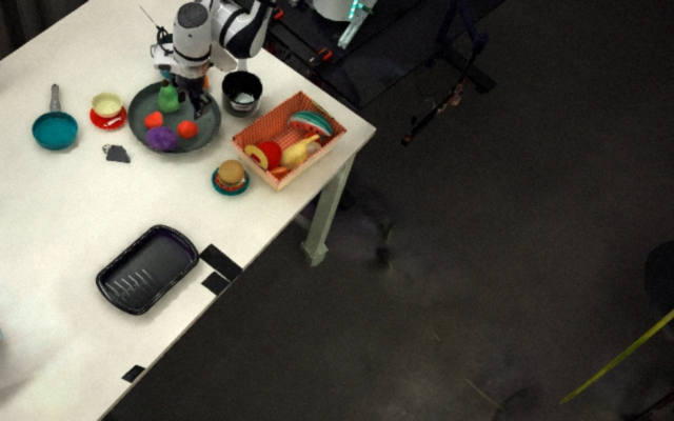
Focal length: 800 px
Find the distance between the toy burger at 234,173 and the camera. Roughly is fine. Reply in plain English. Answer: Looking through the camera, the toy burger at 234,173 is about 2.1 m away.
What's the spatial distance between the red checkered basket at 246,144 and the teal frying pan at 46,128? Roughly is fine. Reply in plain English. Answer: The estimated distance from the teal frying pan at 46,128 to the red checkered basket at 246,144 is 0.5 m.
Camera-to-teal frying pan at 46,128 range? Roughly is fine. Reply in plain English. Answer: The distance between the lens and the teal frying pan at 46,128 is 2.1 m.
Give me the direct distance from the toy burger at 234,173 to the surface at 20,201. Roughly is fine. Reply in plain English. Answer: The toy burger at 234,173 and the surface at 20,201 are 0.5 m apart.
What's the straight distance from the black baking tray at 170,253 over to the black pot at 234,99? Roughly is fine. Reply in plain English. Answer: Measured point to point, the black baking tray at 170,253 and the black pot at 234,99 are 0.5 m apart.
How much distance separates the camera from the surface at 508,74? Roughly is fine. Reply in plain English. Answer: The estimated depth of the surface at 508,74 from the camera is 3.6 m.
